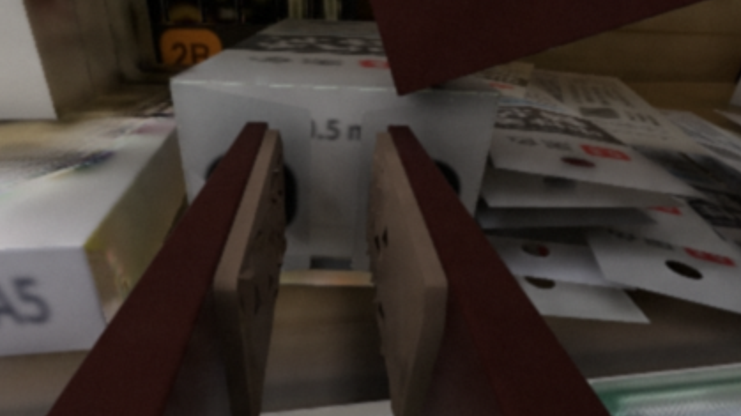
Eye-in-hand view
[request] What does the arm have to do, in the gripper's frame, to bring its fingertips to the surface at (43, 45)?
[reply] Left: 8.1cm; up: 1.5cm; forward: 6.2cm
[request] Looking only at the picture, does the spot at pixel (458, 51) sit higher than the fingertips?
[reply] Yes
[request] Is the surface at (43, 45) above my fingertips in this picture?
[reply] Yes
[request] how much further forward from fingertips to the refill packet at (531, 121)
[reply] 4.0cm
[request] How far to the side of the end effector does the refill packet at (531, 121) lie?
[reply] Right: 5.5cm
